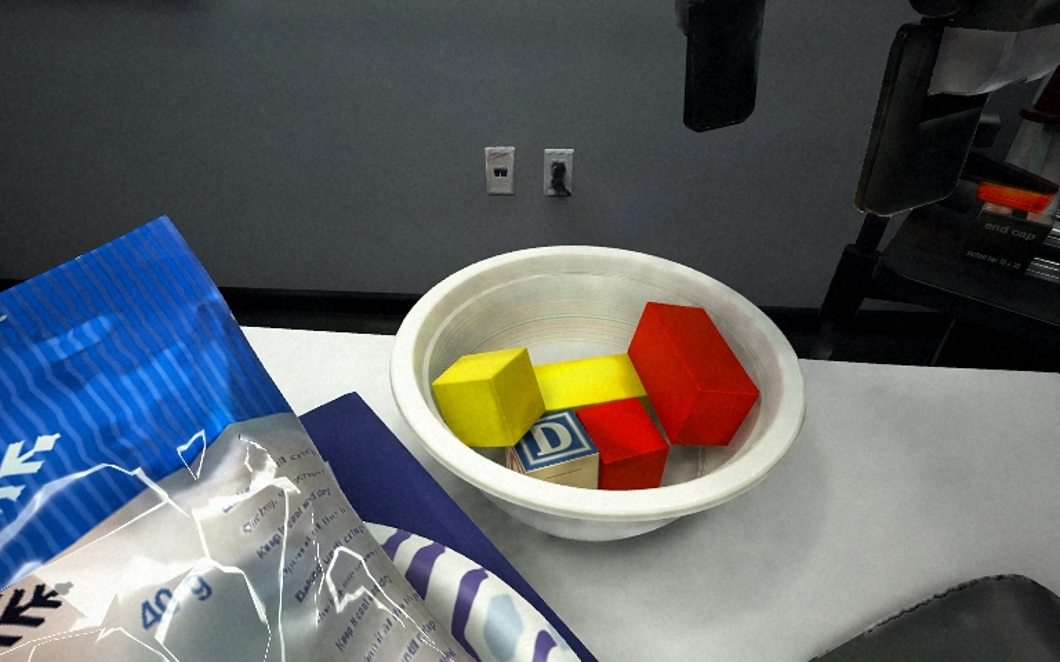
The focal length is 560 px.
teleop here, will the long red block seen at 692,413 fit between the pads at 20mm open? no
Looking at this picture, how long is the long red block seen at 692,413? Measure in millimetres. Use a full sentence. Tip to tip, the long red block seen at 692,413 measures about 65mm.
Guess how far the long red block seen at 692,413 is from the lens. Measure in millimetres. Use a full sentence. Measured from the camera, the long red block seen at 692,413 is 206mm away.
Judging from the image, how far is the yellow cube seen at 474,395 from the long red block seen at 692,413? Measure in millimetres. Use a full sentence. Measured point to point, the yellow cube seen at 474,395 and the long red block seen at 692,413 are 80mm apart.
